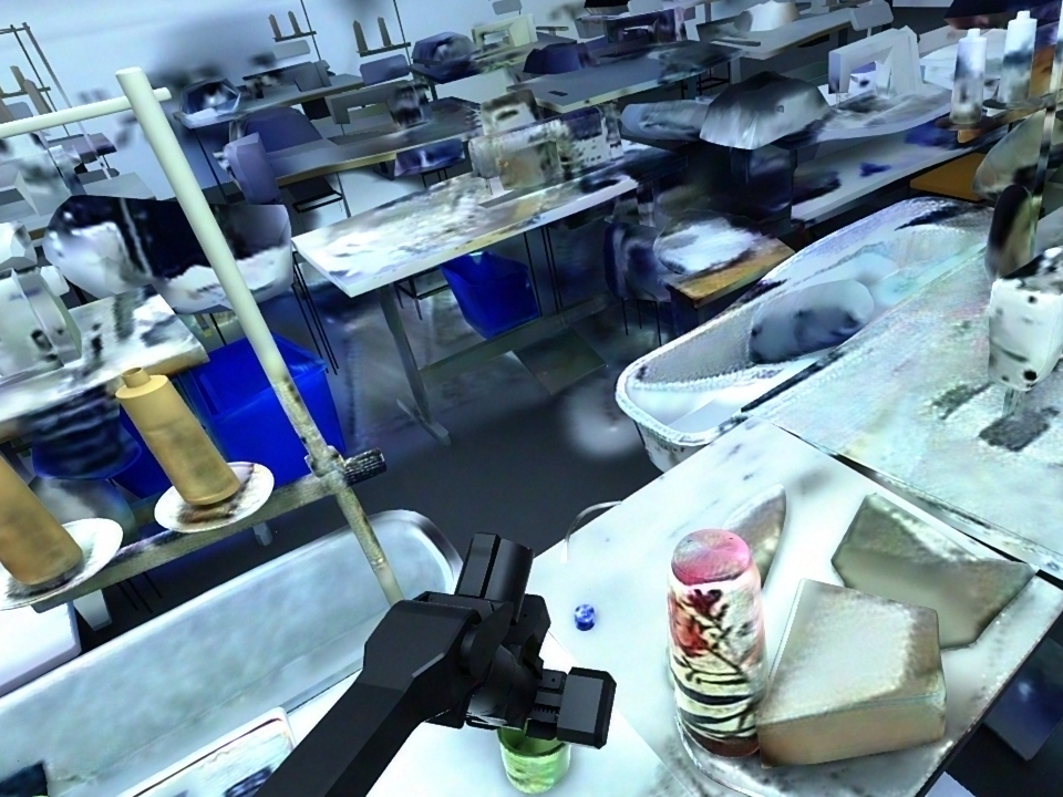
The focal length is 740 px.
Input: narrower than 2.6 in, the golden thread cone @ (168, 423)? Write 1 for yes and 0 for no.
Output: 1
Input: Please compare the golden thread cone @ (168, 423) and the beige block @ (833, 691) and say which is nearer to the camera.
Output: the golden thread cone
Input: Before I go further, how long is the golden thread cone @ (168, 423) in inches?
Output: roughly 5.1 in
